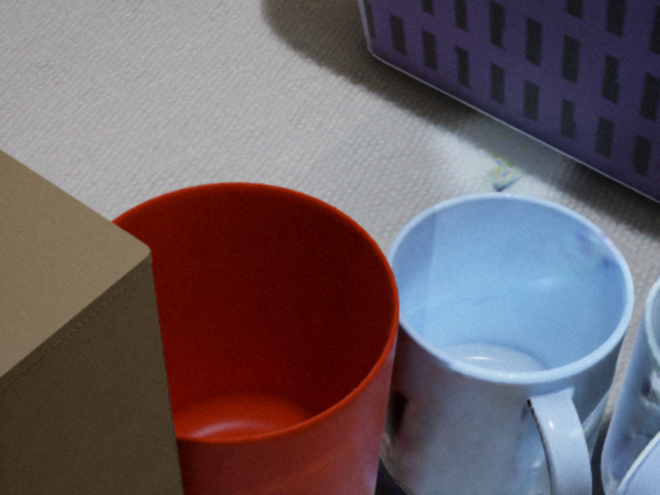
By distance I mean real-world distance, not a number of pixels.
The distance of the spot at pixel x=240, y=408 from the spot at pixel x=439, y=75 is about 20.0 cm.
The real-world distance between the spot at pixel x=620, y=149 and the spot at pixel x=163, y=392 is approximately 29.7 cm.
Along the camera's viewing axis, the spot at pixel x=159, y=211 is 38.7 cm out.
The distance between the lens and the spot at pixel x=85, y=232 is 26.4 cm.
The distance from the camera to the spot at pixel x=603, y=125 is 52.8 cm.
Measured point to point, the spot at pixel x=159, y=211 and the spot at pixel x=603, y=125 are 22.0 cm apart.
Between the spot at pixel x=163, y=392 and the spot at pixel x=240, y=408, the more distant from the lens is the spot at pixel x=240, y=408.
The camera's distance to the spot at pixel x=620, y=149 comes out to 53.2 cm.
